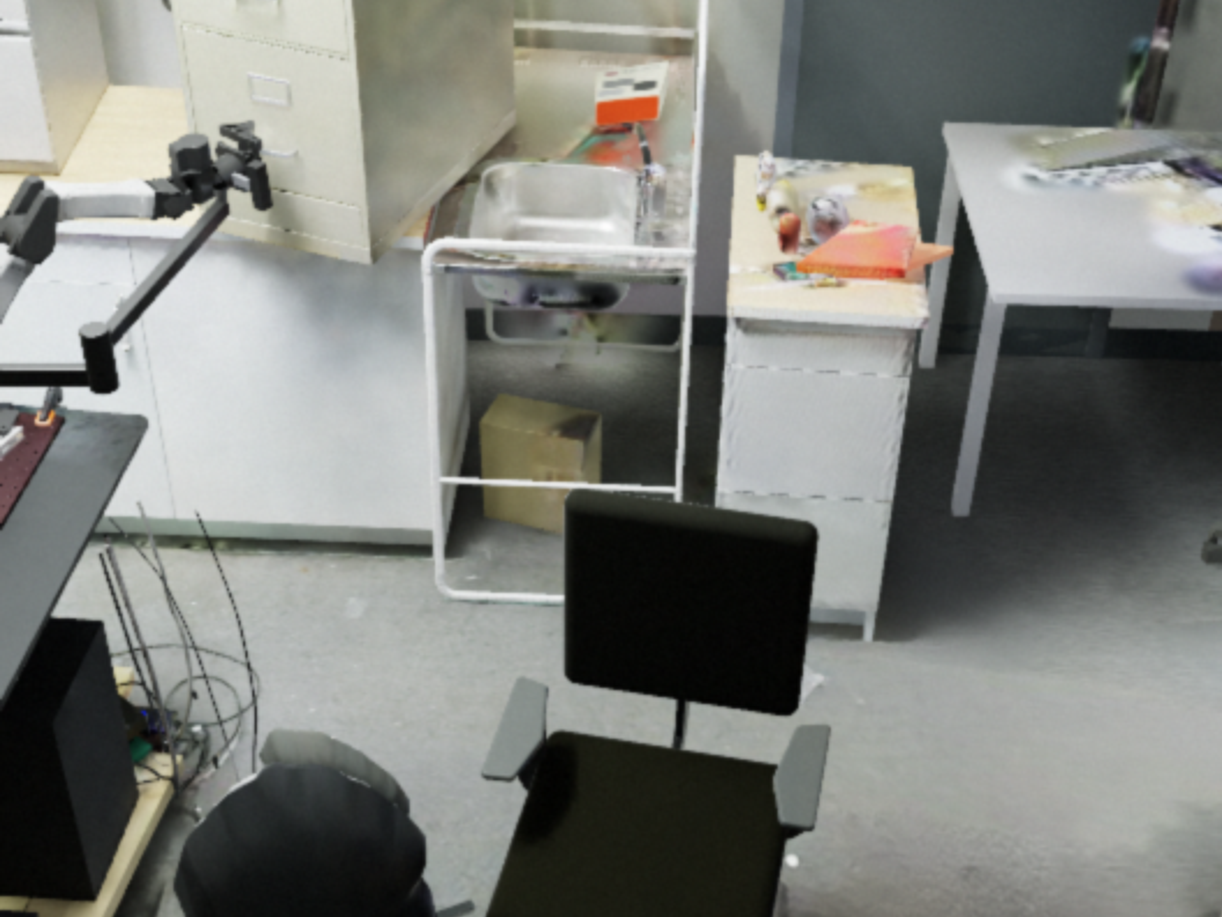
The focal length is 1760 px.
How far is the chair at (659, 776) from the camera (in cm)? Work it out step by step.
Actual size ≈ 54.9 cm
Edge pixels: (483, 761), (821, 791)
Size in the image = √((821 − 483)² + (791 − 761)²) = 339 px
Depth = focal length × actual size / size in the image = 1760 × 54.9 / 339 = 285.0 cm
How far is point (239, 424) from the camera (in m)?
3.912
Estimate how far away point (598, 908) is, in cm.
279.7
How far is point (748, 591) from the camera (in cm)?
290.2
